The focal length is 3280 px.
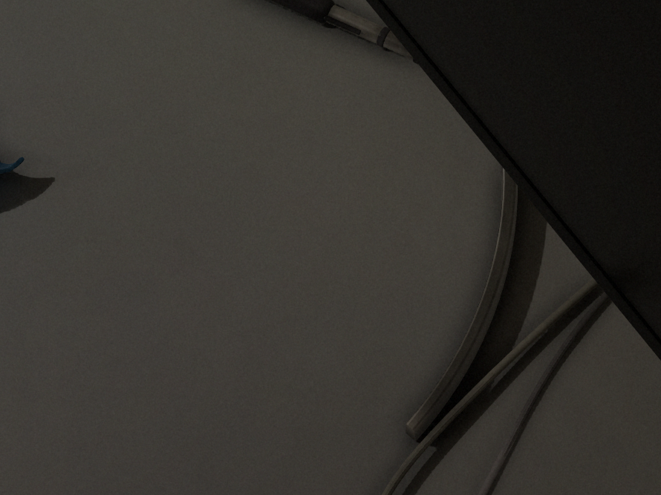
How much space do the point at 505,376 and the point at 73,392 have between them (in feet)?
0.719

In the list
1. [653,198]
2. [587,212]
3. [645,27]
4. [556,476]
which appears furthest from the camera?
[556,476]

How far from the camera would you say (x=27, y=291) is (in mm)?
1689

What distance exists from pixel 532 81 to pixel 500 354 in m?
0.309

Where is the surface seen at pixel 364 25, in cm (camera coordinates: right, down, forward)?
(1.8, -11.7, 172.2)

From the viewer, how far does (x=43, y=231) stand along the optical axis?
170.0cm

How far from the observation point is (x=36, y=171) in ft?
5.618

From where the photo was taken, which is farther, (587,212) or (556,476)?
(556,476)

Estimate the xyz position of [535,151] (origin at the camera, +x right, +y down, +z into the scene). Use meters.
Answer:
(0.090, -0.042, 1.438)

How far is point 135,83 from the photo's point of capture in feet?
5.669

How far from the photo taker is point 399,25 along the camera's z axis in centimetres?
150.2

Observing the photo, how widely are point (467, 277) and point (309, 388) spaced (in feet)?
0.328

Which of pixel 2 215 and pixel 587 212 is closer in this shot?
pixel 587 212

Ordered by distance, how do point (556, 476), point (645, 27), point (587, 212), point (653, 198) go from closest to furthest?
point (645, 27), point (653, 198), point (587, 212), point (556, 476)

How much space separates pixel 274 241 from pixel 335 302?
0.046 m

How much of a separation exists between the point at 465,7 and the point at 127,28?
14.80 inches

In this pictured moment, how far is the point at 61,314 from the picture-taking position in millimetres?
1683

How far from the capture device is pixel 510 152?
1472 millimetres

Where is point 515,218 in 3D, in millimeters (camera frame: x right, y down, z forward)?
(95, -15, 1677)

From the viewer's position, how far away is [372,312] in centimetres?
167.5

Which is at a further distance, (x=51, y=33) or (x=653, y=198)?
(x=51, y=33)

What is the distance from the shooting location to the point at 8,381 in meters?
1.672

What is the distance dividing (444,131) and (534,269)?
0.294 ft
